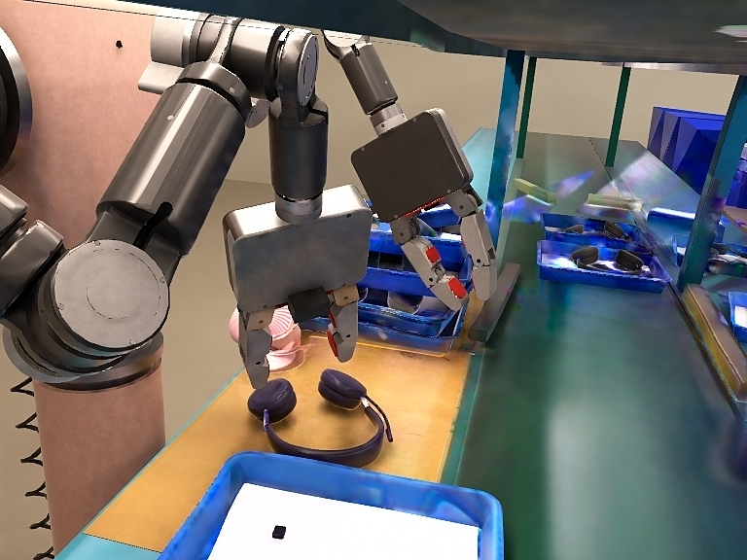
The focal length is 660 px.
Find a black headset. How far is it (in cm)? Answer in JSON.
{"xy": [344, 390], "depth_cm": 89.7}
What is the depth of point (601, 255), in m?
1.706
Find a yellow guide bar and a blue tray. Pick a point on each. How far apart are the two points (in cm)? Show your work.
Yellow guide bar: pixel (703, 316), depth ≈ 129.0 cm
Blue tray: pixel (489, 538), depth ≈ 66.2 cm
Difference in the image plane ≈ 56.5 cm
Depth difference = 129.0 - 66.2 = 62.8 cm
Total distance = sqrt(difference in the image plane^2 + depth difference^2) = sqrt(56.5^2 + 62.8^2) = 84.5 cm
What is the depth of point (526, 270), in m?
1.604
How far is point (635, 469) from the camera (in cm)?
84.1
